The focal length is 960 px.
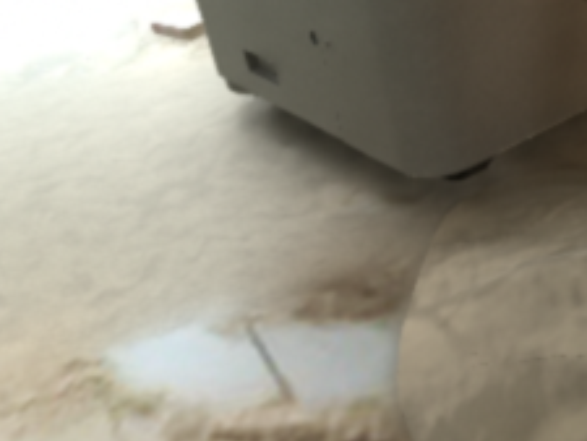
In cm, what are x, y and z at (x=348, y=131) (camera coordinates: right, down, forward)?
(5.6, -9.0, 96.8)

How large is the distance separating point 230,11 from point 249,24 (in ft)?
0.140

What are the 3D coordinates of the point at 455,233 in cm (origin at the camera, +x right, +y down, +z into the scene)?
(15.1, 1.2, 87.9)

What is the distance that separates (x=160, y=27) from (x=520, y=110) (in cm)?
86.7

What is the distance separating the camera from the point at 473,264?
79.7cm

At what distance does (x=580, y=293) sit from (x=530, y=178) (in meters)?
0.287

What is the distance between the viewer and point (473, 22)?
2.707 ft

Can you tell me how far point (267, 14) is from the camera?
1.019 metres

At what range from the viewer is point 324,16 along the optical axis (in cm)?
90.3

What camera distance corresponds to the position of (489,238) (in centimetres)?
84.8

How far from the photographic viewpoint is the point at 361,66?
0.882 m

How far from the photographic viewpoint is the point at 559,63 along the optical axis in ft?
2.922

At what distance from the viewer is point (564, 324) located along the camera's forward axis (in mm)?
653

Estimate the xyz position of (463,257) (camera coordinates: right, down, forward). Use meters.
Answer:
(0.149, 0.032, 0.830)

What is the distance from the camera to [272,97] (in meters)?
1.109

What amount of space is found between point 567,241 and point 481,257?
0.260 feet
